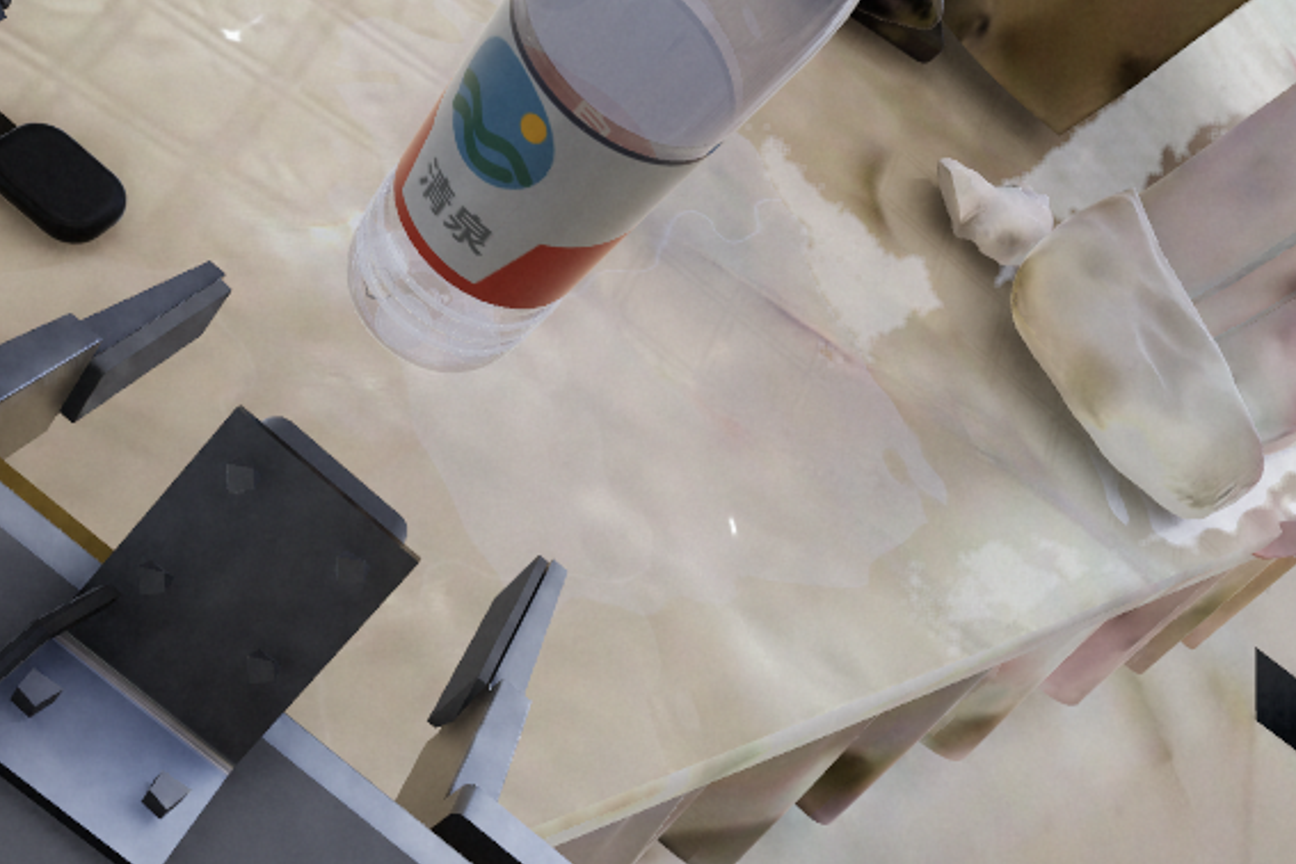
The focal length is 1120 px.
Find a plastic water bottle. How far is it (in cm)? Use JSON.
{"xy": [705, 14], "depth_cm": 21.8}
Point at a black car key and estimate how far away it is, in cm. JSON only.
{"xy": [19, 168], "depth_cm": 30.2}
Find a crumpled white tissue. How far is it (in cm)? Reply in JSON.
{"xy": [1009, 216], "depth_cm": 50.9}
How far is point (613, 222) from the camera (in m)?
0.280
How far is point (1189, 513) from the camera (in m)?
0.495
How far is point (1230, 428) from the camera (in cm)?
47.5
